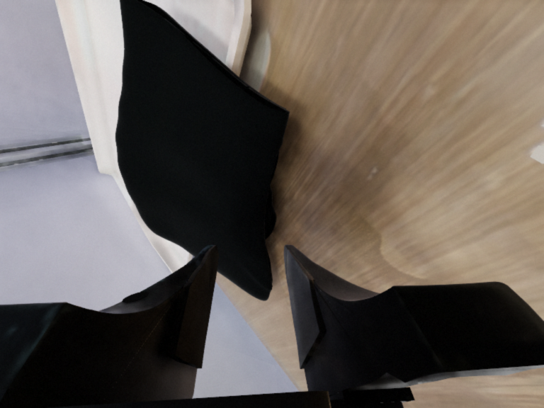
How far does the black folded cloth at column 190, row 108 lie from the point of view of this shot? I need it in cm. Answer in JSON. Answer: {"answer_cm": 13.7}
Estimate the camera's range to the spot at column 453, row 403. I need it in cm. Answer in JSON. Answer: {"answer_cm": 14.5}
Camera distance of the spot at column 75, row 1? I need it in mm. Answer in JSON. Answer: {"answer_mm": 249}
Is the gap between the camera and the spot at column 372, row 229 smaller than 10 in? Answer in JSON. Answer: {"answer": true}
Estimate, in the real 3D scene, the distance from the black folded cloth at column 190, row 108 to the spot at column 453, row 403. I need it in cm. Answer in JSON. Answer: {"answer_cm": 26.2}
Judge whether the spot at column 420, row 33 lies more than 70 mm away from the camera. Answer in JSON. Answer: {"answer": true}
